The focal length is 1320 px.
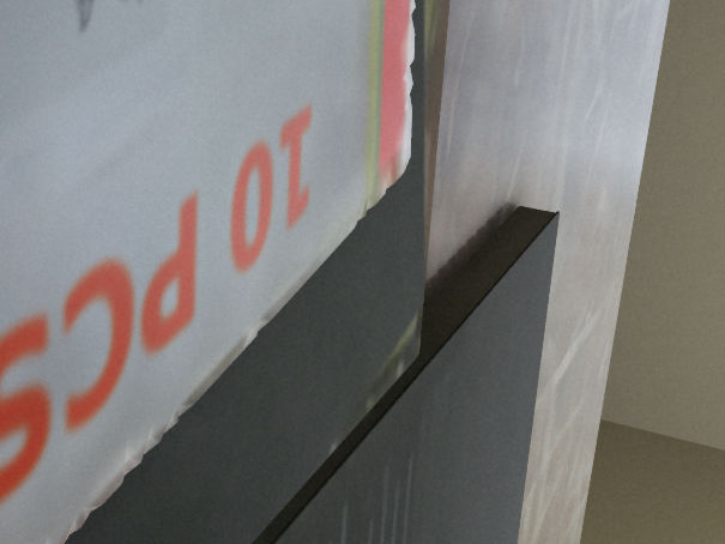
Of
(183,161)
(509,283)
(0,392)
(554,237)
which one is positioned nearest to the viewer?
(0,392)

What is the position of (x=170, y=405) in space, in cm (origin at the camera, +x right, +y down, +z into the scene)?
(-2.3, 1.6, 16.0)

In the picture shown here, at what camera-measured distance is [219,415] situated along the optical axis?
198 mm

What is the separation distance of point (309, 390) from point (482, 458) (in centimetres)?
14.0

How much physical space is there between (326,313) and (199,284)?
73 mm

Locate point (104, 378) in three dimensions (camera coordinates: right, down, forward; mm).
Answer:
(-28, 11, 142)

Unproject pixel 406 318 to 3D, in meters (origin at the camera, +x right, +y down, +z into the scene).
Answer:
(0.009, 0.010, 0.273)

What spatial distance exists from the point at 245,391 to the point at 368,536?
85mm

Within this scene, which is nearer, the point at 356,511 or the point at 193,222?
the point at 193,222

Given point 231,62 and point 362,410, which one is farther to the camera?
point 362,410

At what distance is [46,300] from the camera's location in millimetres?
127

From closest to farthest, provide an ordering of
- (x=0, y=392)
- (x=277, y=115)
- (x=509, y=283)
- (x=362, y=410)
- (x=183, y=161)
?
(x=0, y=392), (x=183, y=161), (x=277, y=115), (x=362, y=410), (x=509, y=283)

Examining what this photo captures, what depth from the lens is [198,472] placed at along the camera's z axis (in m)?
0.195

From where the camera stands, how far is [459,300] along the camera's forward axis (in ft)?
1.072

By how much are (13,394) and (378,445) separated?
0.500 ft

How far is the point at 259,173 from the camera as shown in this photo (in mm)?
168

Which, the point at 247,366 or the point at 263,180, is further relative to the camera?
the point at 247,366

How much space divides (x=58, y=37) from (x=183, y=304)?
0.046 m

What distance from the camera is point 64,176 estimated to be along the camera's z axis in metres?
0.124

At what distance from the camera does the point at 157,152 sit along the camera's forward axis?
5.51 inches

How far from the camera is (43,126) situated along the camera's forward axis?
11.9 cm

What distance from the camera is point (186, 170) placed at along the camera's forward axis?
0.485ft

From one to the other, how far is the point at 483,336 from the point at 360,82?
5.75 inches
